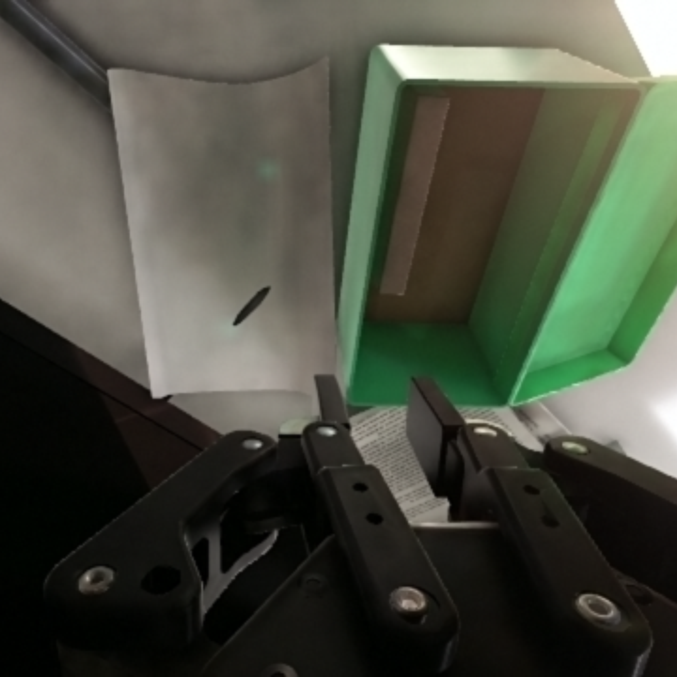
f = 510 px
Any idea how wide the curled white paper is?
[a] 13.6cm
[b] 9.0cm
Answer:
b
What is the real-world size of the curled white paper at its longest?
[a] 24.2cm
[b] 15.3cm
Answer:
b
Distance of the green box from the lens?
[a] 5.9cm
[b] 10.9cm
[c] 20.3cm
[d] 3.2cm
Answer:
c
